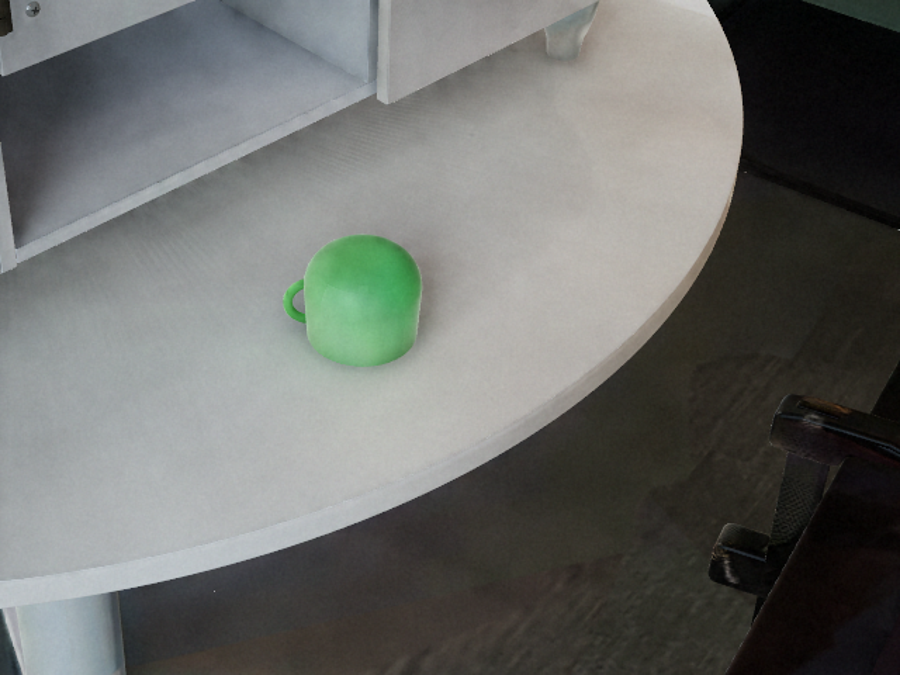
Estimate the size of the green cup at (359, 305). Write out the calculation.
Real size ≈ 7.0 cm
Edges: (321, 354), (403, 249)
Size in pixels = √((403 - 321)² + (354 - 249)²) = 133 px
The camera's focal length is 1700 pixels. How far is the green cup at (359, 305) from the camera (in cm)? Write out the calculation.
Distance from the camera = focal length · real size / size in pixels = 1700 · 7.0 / 133 = 89.5 cm
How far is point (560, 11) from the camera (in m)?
1.056
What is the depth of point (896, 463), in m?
0.647
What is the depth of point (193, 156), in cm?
90.4
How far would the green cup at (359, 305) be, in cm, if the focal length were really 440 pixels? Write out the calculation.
Distance from the camera = focal length · real size / size in pixels = 440 · 7.0 / 133 = 23.2 cm
